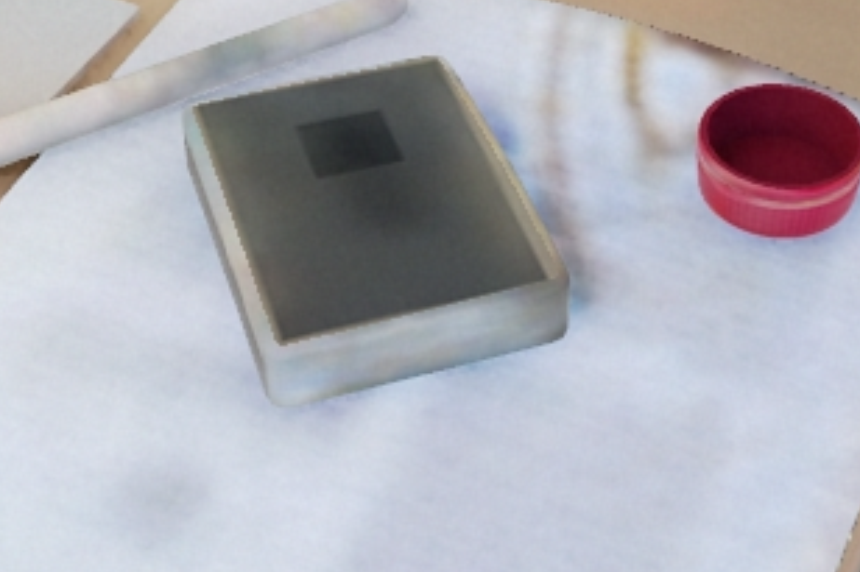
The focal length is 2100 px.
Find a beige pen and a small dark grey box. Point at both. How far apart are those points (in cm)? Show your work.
Beige pen: at (26, 138), depth ≈ 51.2 cm
Small dark grey box: at (330, 255), depth ≈ 47.2 cm
Gap across the image ≈ 8.4 cm
Depth gap = 51.2 - 47.2 = 4.0 cm
Distance = sqrt(gap across the image^2 + depth gap^2) = sqrt(8.4^2 + 4.0^2) = 9.3 cm
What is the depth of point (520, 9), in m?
0.580
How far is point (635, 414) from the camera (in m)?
0.466
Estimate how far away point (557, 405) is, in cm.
46.7
